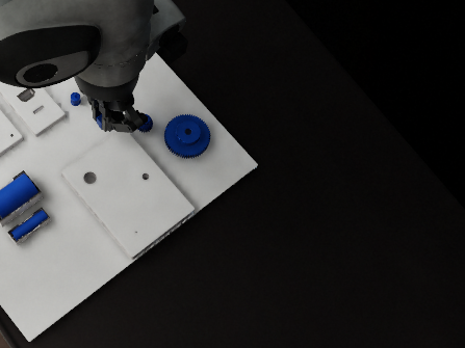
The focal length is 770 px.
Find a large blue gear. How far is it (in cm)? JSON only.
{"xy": [188, 131], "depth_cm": 103.2}
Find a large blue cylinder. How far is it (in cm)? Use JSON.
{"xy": [14, 195], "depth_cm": 97.1}
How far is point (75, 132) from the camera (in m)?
1.037
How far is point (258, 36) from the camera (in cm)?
110.1
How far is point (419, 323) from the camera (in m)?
0.983
